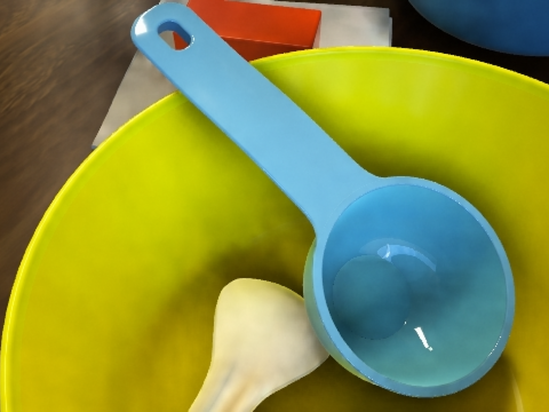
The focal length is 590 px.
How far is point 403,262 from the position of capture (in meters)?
0.198

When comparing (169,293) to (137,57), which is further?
(137,57)

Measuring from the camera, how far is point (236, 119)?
0.554 ft

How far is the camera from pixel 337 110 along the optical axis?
0.646 feet

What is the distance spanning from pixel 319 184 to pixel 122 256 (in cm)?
6.0

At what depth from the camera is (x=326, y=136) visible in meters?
0.172

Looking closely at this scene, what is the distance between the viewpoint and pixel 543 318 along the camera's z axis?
0.187m

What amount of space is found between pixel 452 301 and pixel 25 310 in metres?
0.128

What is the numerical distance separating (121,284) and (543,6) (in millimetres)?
203

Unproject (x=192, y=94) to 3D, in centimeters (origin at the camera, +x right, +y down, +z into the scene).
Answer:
(-2.4, -3.3, 17.1)

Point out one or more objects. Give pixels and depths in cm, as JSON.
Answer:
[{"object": "blue utensil", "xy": [415, 326], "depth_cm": 19.2}]

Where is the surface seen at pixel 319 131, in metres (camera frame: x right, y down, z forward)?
(0.013, -0.022, 0.172)

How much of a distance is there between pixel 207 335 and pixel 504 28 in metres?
0.191

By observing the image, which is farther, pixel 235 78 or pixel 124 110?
pixel 124 110

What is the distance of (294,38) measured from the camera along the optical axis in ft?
0.804

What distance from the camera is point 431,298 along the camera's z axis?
19.5 centimetres

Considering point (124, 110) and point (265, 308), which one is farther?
point (124, 110)

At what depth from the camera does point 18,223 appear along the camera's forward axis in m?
0.229
